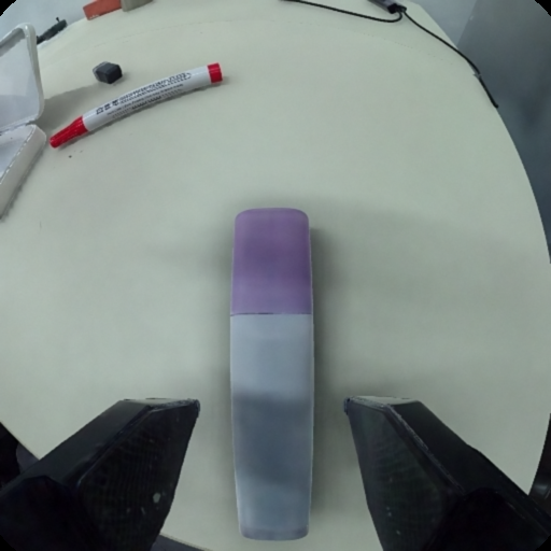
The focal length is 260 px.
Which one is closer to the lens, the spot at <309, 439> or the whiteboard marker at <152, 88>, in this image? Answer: the spot at <309, 439>
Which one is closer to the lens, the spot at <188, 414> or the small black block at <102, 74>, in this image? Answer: the spot at <188, 414>
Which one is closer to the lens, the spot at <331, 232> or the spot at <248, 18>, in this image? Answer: the spot at <331, 232>
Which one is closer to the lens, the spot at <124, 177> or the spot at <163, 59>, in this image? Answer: the spot at <124, 177>
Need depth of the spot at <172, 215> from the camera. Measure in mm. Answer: 107 mm
